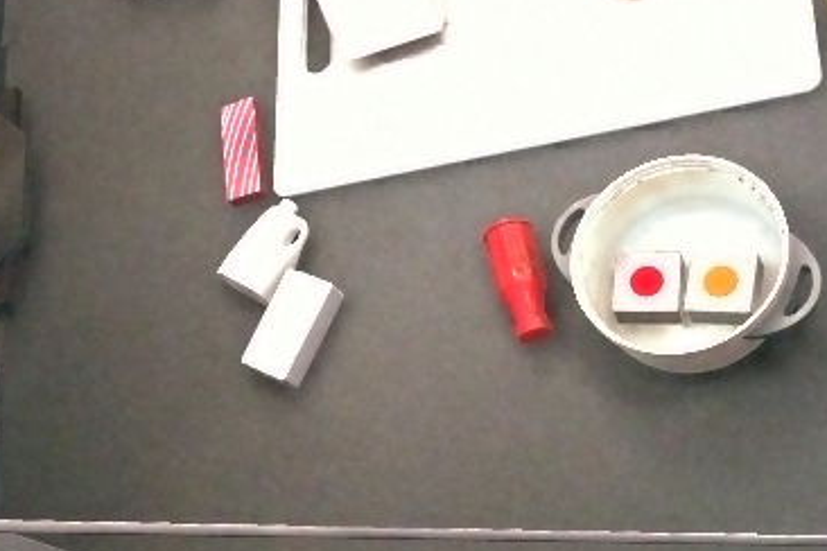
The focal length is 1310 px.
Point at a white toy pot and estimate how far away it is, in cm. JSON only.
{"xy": [651, 208], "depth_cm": 76.7}
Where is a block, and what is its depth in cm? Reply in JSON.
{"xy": [733, 281], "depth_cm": 72.3}
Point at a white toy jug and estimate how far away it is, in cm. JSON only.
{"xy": [247, 265], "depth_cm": 86.2}
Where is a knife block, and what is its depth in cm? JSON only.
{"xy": [378, 3], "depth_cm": 85.1}
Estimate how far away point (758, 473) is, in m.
0.71
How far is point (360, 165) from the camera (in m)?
0.88
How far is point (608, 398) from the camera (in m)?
0.76
